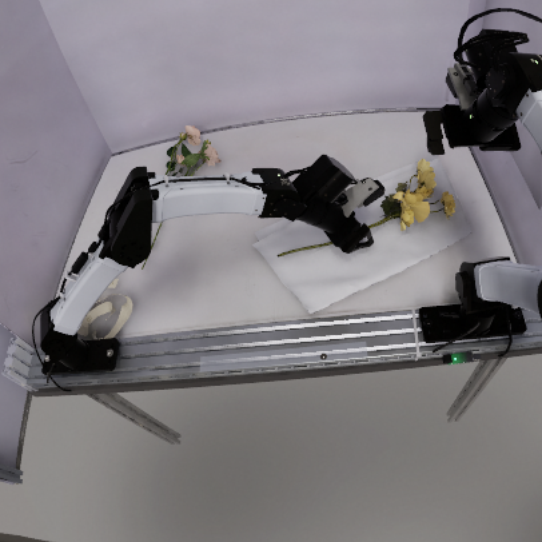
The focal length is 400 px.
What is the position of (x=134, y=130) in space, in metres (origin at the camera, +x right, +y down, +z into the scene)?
(-0.460, -0.470, 1.248)

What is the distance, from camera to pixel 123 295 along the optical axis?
0.871 m

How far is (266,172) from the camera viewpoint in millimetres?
663

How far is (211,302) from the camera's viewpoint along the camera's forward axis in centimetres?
83.4

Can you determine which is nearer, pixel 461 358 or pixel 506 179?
pixel 461 358

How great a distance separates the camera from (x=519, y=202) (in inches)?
29.06

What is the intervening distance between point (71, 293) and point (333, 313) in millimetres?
480

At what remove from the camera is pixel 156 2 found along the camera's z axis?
2.981ft

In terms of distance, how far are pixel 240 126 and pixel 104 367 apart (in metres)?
0.825

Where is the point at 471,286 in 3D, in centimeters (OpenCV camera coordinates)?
(30.8, 1.7, 57.0)

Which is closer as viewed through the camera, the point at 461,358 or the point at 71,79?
the point at 461,358

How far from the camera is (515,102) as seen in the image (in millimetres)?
348

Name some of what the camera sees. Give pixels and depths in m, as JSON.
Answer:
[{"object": "yellow flowers", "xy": [415, 210], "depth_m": 0.811}]

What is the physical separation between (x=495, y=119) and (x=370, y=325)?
0.425m

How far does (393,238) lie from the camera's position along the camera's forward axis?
0.839 metres

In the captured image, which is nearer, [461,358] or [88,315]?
[461,358]

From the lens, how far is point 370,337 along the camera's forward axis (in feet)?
2.332

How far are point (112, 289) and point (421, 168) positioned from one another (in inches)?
30.81
